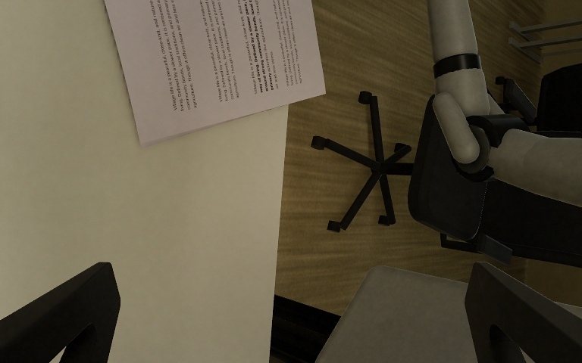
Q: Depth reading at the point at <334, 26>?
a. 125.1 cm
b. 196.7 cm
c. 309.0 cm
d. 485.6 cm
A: b
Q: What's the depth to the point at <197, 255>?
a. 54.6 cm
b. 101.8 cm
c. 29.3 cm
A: a
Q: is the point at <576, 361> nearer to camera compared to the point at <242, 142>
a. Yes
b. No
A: a
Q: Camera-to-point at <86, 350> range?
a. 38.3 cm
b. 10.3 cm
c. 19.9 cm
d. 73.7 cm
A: b
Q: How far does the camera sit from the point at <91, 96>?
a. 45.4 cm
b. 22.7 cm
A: a
